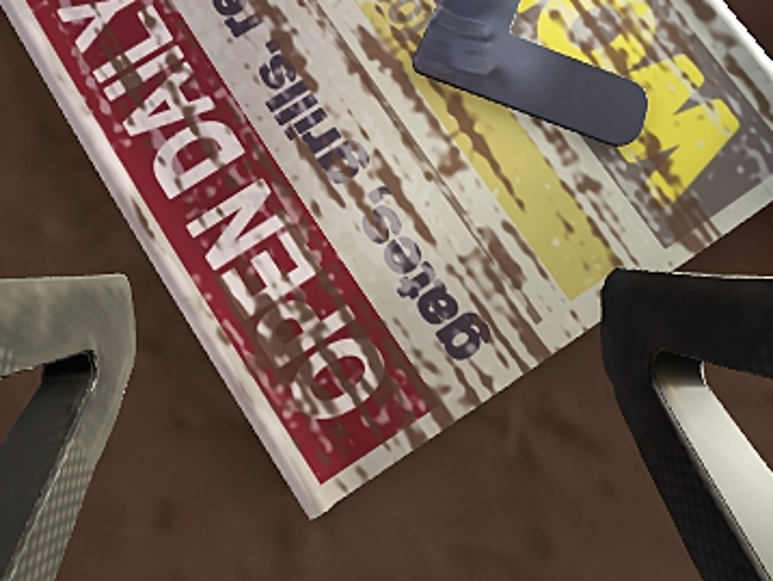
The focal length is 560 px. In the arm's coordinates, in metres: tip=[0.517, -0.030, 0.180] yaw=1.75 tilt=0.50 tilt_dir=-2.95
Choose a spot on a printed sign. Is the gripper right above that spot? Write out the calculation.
Printed sign: pixel (346, 338)
Where the gripper would land: (346, 322)
Error right in the picture ≈ 0.000 m
Error up in the picture ≈ -0.006 m
Picture right, in the arm's axes = (cos(yaw), sin(yaw)) = (cos(1.75), sin(1.75)) = (-0.178, 0.984)
Picture up, in the arm's axes = (-sin(yaw), cos(yaw)) = (-0.984, -0.178)
Move = error right × picture right + error up × picture up = 0.000 × (-0.178, 0.984) + (-0.006) × (-0.984, -0.178) = (0.006, 0.001) m
Target = tip + move = (0.517, -0.030) + (0.006, 0.001) = (0.523, -0.029) m
Distance to move = √(0.006² + 0.001²) = 0.006 m
Lined up (within 0.02 m)? 0.006 < 0.02, so yes
